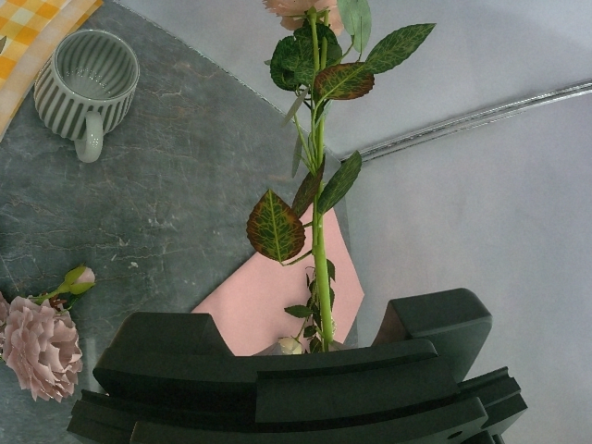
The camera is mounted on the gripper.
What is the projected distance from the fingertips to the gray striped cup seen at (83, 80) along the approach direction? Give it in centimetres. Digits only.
16.5
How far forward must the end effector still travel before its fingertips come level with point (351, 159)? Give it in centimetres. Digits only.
3.5
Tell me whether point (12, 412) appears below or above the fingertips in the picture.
below
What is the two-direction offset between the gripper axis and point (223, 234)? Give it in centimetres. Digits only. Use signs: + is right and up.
(-9.2, -3.6)
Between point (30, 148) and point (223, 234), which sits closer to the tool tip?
point (223, 234)
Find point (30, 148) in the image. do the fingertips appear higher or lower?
lower
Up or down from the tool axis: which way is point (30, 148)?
up
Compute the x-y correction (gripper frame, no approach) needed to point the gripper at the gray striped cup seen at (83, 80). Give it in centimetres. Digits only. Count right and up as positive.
(-23.3, +18.0)
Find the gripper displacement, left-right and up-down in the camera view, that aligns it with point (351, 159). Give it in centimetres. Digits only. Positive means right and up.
(+2.6, +9.9)
